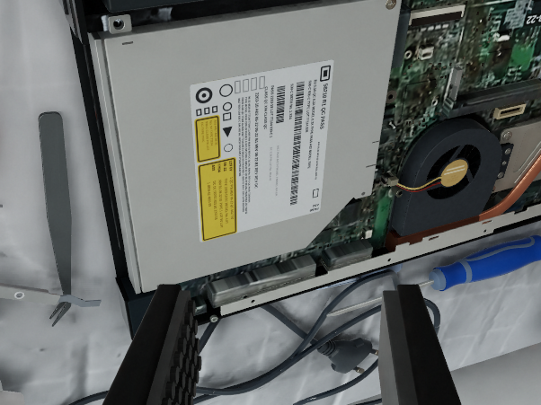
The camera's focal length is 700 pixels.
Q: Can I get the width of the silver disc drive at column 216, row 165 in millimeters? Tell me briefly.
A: I'd put it at 130mm.
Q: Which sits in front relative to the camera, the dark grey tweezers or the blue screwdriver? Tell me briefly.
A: The dark grey tweezers is closer.
